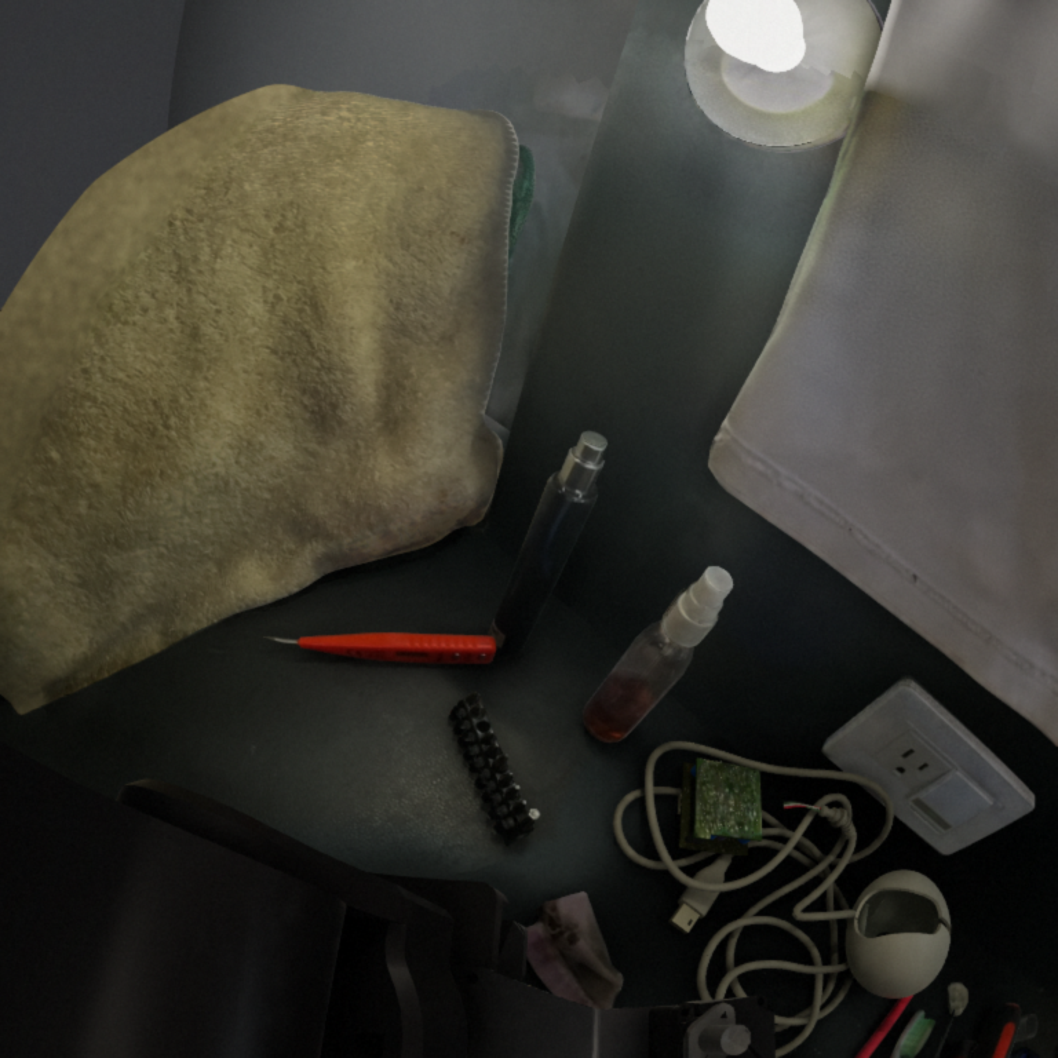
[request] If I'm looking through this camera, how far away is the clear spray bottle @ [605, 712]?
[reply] 28.1 cm
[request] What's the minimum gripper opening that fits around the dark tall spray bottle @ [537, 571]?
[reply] 2.4 cm
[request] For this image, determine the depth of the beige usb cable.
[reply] 22.4 cm
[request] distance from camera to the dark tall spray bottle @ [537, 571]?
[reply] 27.7 cm
